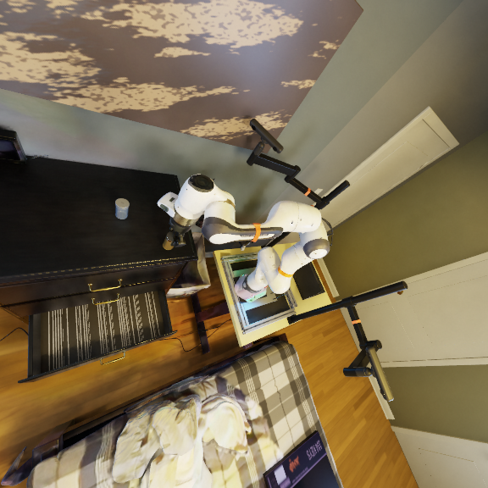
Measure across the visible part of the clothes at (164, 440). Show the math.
Actual span ≈ 66.0 cm
Opposite edges: (116, 440), (247, 440)
Span in pixels = 247 − 116 = 131 px
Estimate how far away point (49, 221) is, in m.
0.719
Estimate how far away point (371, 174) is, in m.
1.829
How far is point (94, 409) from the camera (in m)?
1.359
